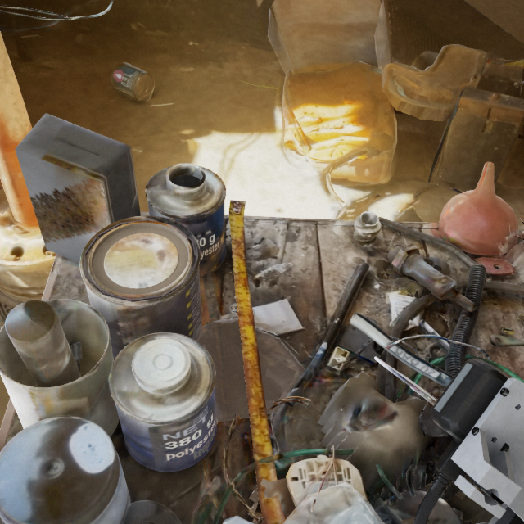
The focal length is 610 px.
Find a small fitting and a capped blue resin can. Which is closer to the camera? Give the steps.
Small fitting: at (365, 225), depth ≈ 72.5 cm
Capped blue resin can: at (149, 427), depth ≈ 47.3 cm
Compare the depths: 47.3 < 72.5
Answer: capped blue resin can
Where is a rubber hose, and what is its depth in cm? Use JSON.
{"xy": [397, 330], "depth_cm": 64.7}
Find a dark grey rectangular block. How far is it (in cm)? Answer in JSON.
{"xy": [70, 182], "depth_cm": 59.8}
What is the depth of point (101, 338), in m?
0.520
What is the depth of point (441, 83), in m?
1.902
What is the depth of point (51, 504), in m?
0.417
